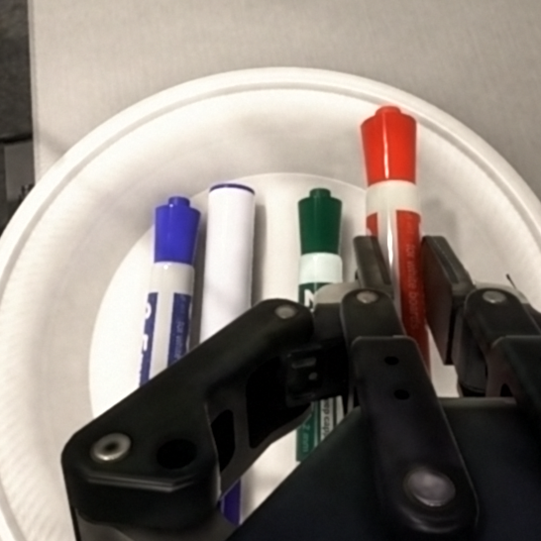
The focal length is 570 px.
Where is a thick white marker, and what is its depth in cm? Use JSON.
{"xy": [219, 289], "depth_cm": 21.7}
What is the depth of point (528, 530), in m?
0.075
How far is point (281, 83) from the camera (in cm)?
23.2
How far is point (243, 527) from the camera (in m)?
0.077
